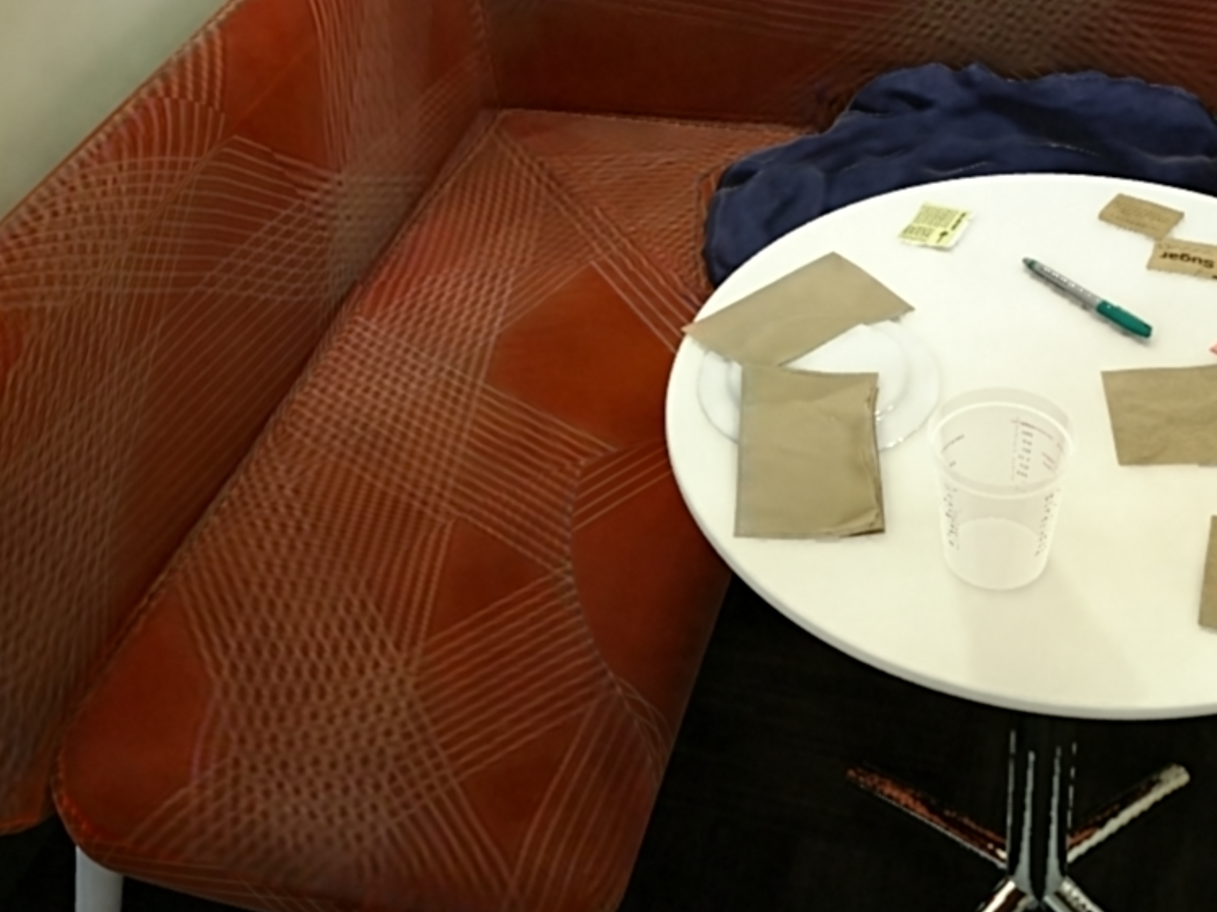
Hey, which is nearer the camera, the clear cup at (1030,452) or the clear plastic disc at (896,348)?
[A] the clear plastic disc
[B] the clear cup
[B]
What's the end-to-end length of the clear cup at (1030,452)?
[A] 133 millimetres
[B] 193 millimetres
[A]
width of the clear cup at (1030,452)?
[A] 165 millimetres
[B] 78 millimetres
[B]
